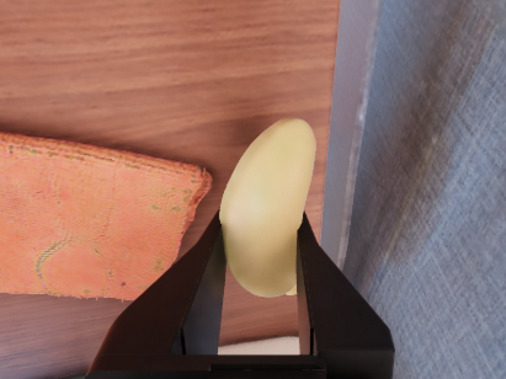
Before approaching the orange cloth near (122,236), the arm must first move seven centimetres left and three centimetres down.
